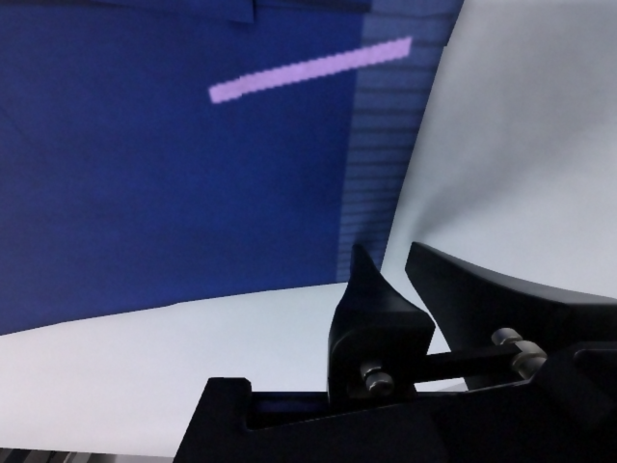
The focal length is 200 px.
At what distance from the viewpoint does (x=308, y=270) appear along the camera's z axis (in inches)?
5.20

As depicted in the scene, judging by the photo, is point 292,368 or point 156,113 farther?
point 292,368

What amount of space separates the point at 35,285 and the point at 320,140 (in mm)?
179

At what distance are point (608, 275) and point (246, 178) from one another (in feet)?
1.076

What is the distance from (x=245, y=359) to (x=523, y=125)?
26.9cm

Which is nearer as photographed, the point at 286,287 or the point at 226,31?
the point at 226,31

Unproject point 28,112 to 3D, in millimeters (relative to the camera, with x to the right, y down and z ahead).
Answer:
(-98, -42, 70)

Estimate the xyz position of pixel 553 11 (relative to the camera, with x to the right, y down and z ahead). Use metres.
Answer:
(0.091, -0.082, 0.074)

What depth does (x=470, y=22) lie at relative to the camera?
7.4 centimetres

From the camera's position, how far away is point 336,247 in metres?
0.123

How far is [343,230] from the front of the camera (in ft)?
0.381

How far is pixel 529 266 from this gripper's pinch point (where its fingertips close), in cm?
14.4

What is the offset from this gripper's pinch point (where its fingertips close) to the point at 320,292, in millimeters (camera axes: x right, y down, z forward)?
(-36, 33, 35)

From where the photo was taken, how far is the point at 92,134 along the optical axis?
0.076 metres

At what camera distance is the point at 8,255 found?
10.2cm

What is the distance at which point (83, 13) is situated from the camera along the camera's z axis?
0.059m

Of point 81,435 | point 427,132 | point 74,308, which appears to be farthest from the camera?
point 81,435

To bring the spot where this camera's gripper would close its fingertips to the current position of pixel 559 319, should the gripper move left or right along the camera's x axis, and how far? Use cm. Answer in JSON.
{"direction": "right", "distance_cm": 1.6}

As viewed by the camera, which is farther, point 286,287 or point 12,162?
point 286,287

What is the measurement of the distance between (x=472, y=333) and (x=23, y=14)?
0.174m

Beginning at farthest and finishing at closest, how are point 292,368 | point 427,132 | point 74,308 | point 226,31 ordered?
point 292,368
point 74,308
point 427,132
point 226,31

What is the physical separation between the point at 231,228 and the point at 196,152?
0.129 ft

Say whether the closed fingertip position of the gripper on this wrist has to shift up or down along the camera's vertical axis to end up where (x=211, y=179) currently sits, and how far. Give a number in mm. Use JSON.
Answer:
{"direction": "up", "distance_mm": 38}

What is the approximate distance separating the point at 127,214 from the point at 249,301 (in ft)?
0.303

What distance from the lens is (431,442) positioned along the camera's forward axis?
1.19 inches

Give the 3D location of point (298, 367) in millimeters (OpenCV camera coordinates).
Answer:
(-12, 156, 229)

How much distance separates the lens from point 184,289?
5.11 inches
